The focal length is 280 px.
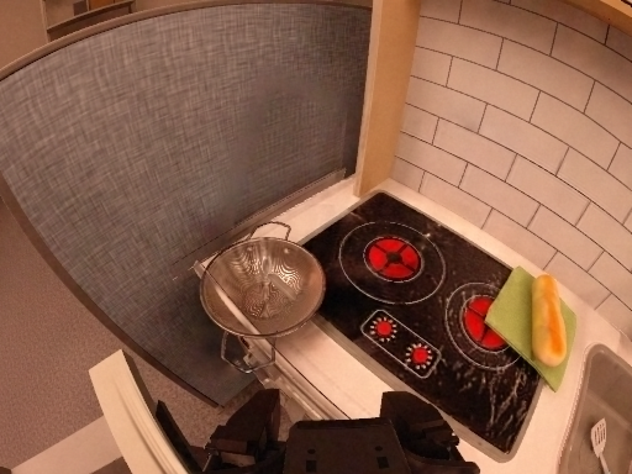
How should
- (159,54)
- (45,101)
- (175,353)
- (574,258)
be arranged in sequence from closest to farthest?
(45,101), (159,54), (574,258), (175,353)

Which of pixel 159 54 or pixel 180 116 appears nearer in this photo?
pixel 159 54

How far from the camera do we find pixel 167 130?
23.1cm

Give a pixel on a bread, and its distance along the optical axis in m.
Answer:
[544, 288], 0.201 m

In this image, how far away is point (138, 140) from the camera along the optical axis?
0.699 feet

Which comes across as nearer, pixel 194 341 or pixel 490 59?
pixel 490 59

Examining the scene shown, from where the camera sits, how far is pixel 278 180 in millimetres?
396

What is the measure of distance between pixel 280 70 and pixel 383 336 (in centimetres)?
30.6

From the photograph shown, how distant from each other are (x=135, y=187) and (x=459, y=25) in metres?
0.370

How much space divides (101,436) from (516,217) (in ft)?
1.523

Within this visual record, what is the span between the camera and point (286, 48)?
0.902 ft

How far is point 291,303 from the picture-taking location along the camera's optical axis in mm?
228

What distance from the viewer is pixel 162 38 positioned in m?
0.173

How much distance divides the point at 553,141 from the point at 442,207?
0.170m

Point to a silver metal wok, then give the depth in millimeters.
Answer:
(277, 314), 221 millimeters

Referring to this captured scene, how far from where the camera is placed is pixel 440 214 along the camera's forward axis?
0.326 metres

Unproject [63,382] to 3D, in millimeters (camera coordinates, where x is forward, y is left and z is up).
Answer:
(620, 942, -541)

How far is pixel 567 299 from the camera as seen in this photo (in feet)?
0.748

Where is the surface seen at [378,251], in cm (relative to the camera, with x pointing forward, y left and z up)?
(27.3, -6.3, -1.4)
